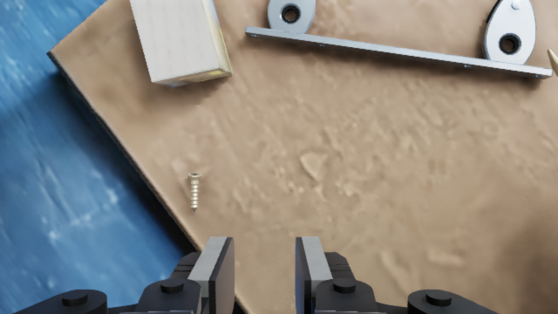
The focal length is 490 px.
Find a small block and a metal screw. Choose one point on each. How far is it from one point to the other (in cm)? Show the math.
Small block: pixel (191, 43), depth ≈ 21.0 cm
Metal screw: pixel (195, 182), depth ≈ 23.0 cm
Gap in the image plane ≈ 6.1 cm
Depth gap = 23.0 − 21.0 = 2.0 cm
Total distance = √(gap in the image plane² + depth gap²) = √(6.1² + 2.0²) = 6.4 cm
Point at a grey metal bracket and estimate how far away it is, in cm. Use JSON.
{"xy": [508, 21], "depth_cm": 21.1}
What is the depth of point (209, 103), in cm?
23.2
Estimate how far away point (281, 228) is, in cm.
23.2
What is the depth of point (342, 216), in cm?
22.8
